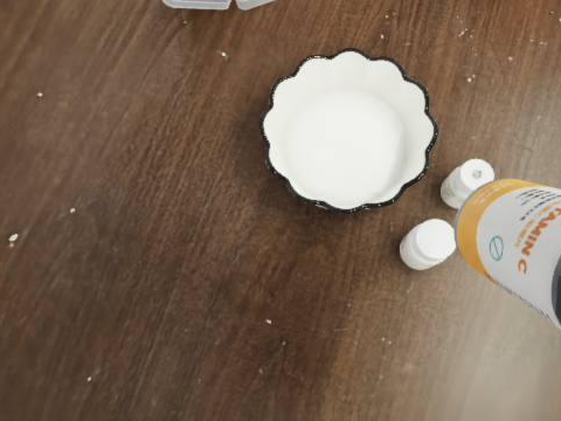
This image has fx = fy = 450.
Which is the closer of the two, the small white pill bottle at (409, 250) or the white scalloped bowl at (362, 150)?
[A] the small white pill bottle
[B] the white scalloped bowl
A
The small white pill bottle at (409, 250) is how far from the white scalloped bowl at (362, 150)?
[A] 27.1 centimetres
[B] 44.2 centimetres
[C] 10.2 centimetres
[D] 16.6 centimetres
C
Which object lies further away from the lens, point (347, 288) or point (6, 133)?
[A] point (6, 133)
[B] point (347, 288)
A
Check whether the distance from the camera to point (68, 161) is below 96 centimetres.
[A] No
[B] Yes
B
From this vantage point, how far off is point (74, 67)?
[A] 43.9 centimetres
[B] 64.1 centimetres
A
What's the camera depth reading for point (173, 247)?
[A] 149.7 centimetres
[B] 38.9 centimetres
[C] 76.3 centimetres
B
